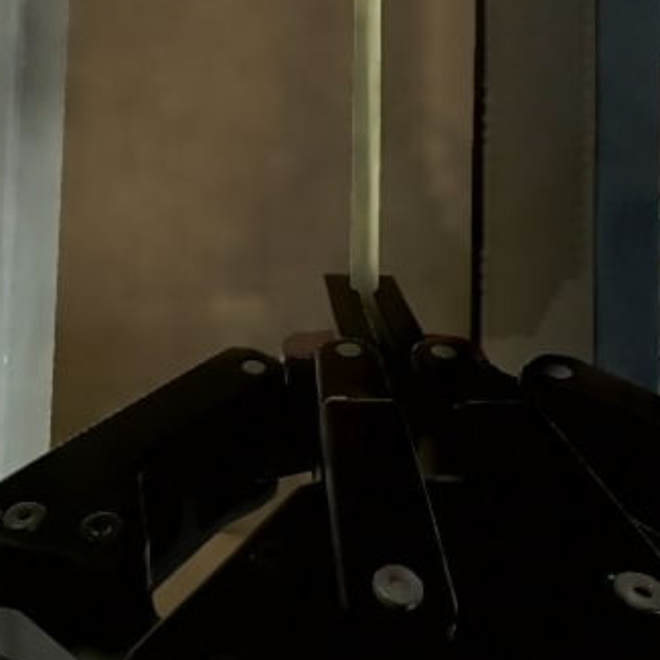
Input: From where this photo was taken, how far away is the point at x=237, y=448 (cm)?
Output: About 12.1 cm from the camera.
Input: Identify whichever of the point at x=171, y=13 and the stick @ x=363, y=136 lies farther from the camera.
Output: Looks like the point at x=171, y=13.
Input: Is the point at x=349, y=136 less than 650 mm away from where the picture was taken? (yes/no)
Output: Yes
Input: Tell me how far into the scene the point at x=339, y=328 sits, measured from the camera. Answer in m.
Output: It's 0.141 m away.
